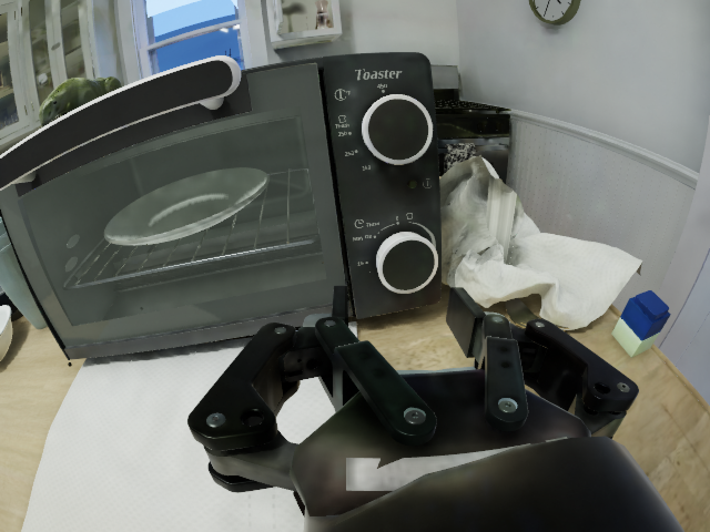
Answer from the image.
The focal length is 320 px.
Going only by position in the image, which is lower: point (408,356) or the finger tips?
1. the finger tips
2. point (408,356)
2
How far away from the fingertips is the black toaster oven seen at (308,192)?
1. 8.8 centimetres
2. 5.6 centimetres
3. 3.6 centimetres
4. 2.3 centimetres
1
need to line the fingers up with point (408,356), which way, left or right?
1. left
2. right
2
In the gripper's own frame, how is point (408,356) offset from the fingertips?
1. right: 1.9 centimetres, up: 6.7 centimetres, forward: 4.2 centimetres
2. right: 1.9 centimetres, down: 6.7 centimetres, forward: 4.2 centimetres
2
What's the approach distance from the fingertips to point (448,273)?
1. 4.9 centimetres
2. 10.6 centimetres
2
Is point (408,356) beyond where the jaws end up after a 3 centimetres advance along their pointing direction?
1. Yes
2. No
1
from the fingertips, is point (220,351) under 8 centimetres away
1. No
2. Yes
1
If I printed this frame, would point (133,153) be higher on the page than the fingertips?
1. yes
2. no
1
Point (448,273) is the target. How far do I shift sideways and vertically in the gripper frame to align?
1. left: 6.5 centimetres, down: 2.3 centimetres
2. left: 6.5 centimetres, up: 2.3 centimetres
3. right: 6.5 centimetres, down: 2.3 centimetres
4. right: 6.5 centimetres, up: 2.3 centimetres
3
